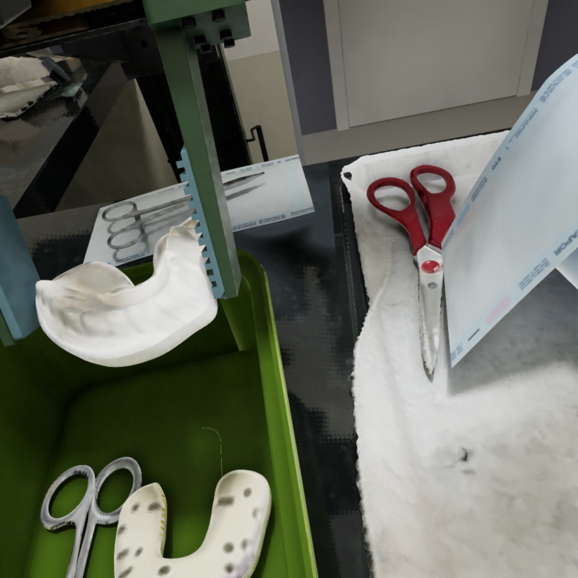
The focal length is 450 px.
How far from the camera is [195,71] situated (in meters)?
0.14

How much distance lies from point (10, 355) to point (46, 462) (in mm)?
59

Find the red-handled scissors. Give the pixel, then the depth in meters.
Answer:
[410, 220], 0.344 meters

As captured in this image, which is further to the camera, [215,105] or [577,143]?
[215,105]

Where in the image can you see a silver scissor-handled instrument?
(138, 221)

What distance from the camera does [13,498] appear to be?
212 millimetres

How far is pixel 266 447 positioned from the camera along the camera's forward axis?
22.7 centimetres

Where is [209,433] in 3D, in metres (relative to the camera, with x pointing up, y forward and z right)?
(-0.077, 0.239, -0.042)

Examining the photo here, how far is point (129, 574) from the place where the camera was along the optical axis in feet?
0.58

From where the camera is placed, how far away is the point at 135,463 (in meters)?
0.23

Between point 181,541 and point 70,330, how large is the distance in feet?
0.39

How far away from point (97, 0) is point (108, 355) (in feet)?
0.32

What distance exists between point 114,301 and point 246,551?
111 millimetres

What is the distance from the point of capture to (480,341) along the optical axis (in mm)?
274

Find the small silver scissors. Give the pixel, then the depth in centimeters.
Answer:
(86, 503), 21.8 centimeters

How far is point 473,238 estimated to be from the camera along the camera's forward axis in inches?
10.38

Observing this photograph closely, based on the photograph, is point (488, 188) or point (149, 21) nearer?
point (149, 21)

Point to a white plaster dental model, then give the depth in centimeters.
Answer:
[107, 305], 15.1 centimeters

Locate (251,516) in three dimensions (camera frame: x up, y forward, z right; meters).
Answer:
(-0.095, 0.187, -0.016)

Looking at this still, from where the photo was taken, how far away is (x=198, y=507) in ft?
0.70

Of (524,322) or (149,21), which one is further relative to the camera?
(524,322)
